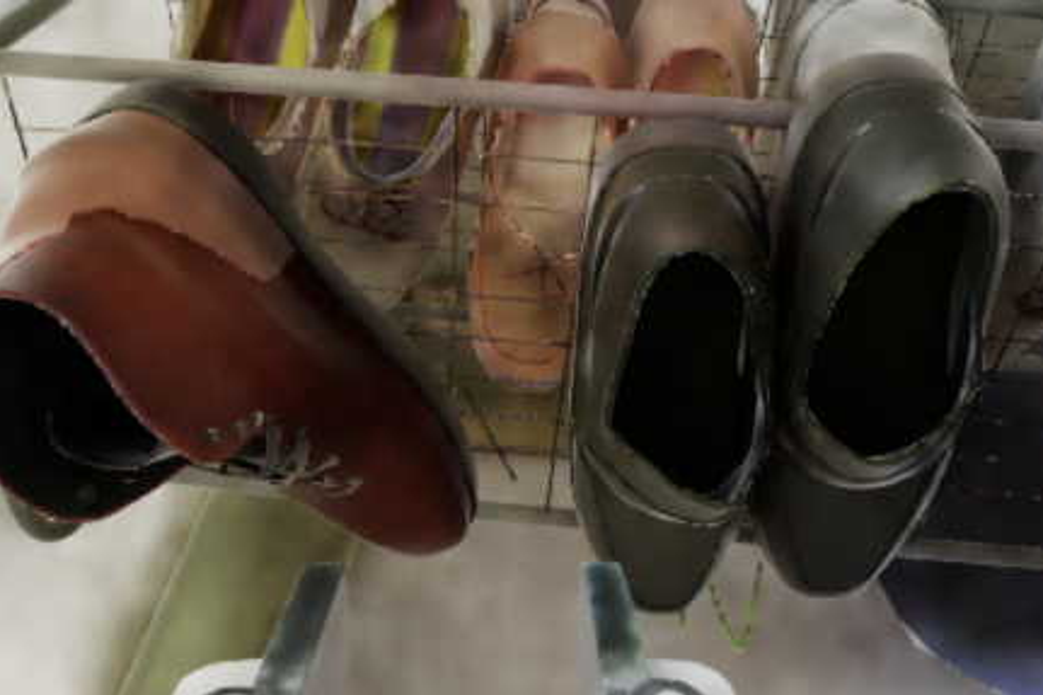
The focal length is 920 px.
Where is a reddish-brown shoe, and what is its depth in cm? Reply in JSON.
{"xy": [204, 345], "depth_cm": 35.9}
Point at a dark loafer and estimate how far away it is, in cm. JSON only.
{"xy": [886, 381], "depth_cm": 46.6}
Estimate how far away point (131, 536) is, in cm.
70.6
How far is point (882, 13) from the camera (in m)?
0.526
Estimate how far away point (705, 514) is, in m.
0.433
